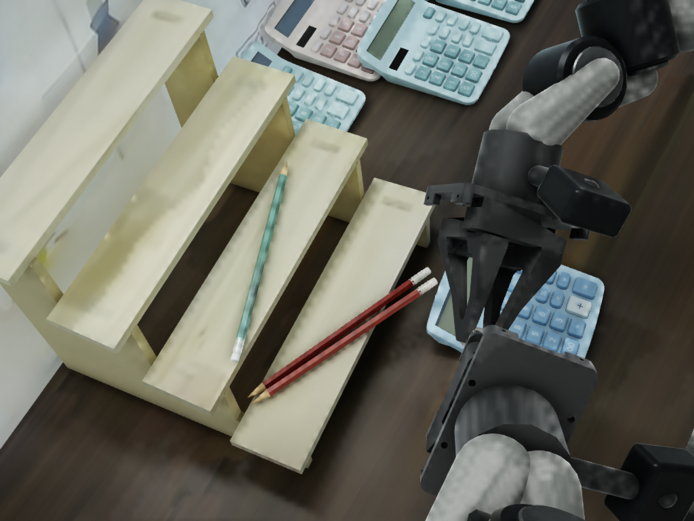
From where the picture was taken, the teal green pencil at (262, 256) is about 799 mm away.
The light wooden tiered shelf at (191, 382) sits 748 mm from the camera.
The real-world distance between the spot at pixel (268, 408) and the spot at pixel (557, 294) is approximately 302 mm.
